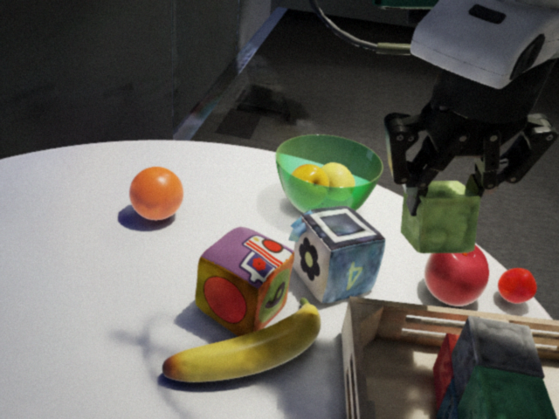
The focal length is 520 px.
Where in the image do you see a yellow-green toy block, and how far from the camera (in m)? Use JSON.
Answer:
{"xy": [450, 211], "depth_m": 0.464}

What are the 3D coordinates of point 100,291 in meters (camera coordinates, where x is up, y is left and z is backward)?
(-0.092, 0.202, -0.587)

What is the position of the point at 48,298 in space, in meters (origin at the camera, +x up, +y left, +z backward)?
(-0.098, 0.252, -0.569)

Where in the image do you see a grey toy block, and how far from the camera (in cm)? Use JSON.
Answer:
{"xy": [479, 334], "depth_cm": 44.2}

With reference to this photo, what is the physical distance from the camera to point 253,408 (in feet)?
1.577

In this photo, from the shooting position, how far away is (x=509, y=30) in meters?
0.303

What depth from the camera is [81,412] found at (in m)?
0.460

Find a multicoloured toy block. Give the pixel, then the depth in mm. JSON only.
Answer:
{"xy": [248, 295], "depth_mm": 518}

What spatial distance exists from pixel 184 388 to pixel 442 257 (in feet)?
1.051

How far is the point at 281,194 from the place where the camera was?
2.634ft

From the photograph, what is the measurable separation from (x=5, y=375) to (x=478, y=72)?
471 millimetres

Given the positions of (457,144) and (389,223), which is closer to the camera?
(457,144)

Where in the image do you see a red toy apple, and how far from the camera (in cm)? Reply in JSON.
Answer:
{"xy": [467, 285], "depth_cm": 59.3}

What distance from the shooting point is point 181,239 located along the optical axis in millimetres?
682

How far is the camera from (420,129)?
41.7cm

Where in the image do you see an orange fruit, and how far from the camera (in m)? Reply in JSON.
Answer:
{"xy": [145, 193], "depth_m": 0.668}

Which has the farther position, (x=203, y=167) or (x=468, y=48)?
(x=203, y=167)

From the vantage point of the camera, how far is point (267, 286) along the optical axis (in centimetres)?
52.7

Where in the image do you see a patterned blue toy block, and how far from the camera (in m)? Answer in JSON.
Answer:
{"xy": [323, 262], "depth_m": 0.582}

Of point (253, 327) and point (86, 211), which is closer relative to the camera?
point (253, 327)

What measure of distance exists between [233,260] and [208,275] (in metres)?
0.032

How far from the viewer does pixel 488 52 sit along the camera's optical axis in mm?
297

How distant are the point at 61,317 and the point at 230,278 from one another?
18.7cm
